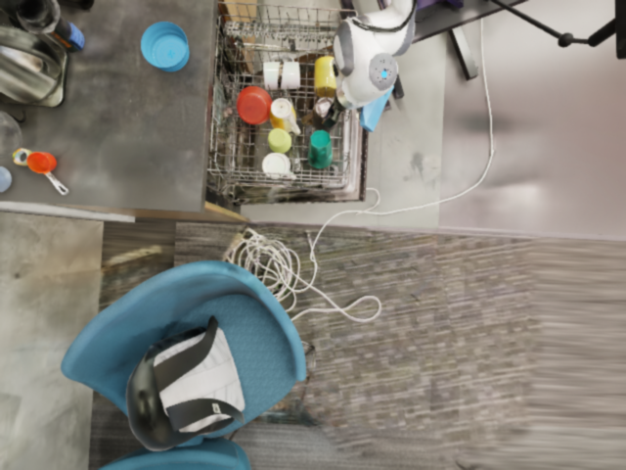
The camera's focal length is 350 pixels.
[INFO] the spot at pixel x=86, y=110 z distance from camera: 941 millimeters
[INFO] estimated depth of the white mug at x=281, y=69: 1124 millimeters
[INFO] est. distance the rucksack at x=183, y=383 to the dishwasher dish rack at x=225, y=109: 899 millimeters
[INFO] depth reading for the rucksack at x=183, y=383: 1065 millimeters
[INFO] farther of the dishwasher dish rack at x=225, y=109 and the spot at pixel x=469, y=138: The spot at pixel x=469, y=138
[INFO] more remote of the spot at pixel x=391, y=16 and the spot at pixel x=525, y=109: The spot at pixel x=525, y=109
